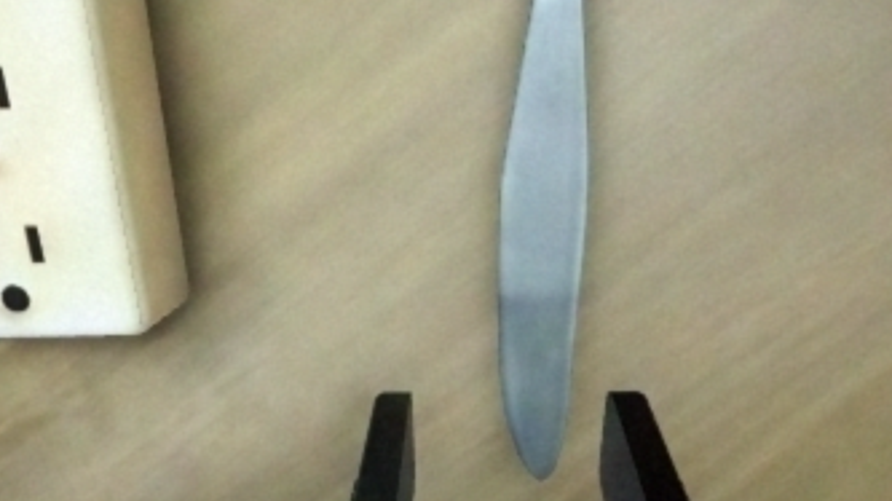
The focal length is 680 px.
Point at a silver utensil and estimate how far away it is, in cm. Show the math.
Position in the image: (531, 250)
Edges: (498, 200), (589, 200)
Apparent span = 589 - 498 = 91 px
True span ~ 2.0 cm
Depth = focal length * true span / apparent span = 680 * 2.0 / 91 = 14.9 cm
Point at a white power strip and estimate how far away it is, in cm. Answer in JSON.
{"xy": [38, 229], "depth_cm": 13.0}
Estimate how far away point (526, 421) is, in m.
0.171
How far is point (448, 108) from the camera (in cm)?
14.9
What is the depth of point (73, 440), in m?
0.175
